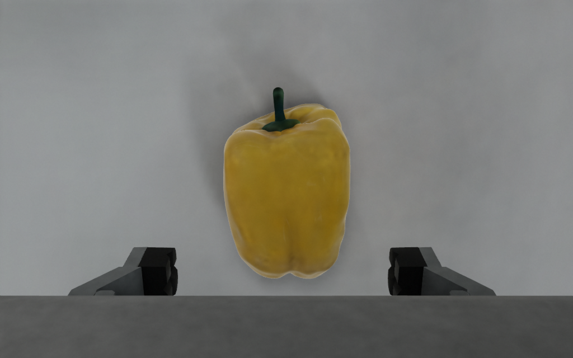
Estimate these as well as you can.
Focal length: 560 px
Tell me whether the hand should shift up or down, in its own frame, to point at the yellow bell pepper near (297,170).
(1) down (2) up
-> 2
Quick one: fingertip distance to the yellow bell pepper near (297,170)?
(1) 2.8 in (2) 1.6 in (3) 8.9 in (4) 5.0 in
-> 1
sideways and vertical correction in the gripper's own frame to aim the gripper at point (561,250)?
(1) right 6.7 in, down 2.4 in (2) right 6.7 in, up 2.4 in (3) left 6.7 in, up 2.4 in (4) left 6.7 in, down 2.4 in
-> 1
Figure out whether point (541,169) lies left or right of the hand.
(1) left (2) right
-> 2
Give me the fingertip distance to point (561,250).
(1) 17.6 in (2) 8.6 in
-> 2
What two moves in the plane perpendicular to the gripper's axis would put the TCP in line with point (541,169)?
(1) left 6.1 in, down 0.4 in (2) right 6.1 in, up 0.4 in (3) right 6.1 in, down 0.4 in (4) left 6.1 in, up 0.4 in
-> 3
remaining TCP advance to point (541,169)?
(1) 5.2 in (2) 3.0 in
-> 1
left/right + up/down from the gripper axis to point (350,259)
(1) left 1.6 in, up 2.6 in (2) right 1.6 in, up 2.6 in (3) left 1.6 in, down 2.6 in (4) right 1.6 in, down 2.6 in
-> 4
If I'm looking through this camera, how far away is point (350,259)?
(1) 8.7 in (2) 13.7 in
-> 2
